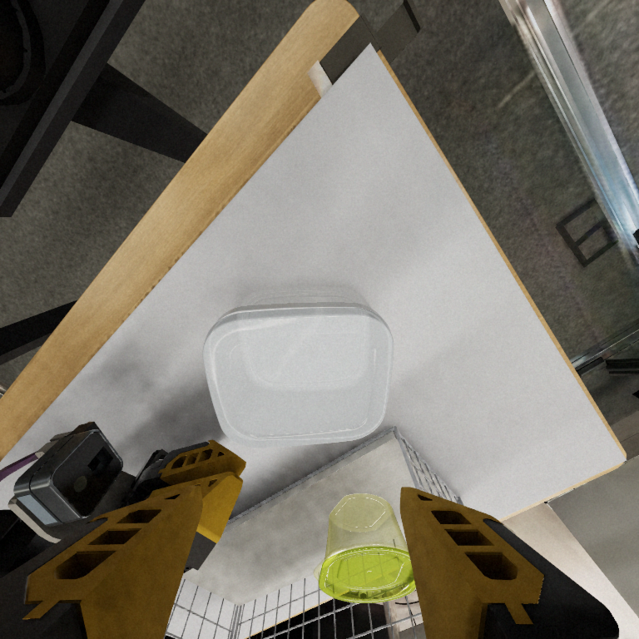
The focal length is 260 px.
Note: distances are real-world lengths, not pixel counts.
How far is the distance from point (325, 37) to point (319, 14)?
0.039 feet

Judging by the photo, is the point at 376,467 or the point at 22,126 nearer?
the point at 22,126

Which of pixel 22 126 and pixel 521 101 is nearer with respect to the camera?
pixel 22 126

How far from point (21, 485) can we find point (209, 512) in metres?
0.11

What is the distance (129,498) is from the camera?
0.632ft

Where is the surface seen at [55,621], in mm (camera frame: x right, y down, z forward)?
(-54, 62, 53)

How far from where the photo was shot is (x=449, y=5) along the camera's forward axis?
614 mm

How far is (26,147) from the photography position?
0.18m

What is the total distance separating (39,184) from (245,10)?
0.73 meters

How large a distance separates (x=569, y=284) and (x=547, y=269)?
0.11 m

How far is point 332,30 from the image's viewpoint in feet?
0.57

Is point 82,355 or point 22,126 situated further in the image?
point 82,355

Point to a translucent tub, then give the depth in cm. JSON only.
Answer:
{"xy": [367, 520], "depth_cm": 26.8}

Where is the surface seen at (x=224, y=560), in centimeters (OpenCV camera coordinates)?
(-13.1, 33.0, 35.2)

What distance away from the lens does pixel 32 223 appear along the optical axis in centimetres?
78.6

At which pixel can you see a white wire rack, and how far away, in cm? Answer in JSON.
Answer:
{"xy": [294, 514], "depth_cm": 31.4}

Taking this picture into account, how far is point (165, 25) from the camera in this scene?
619mm

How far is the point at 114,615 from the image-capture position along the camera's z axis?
2.61 inches

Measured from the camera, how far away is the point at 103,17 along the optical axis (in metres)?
0.15
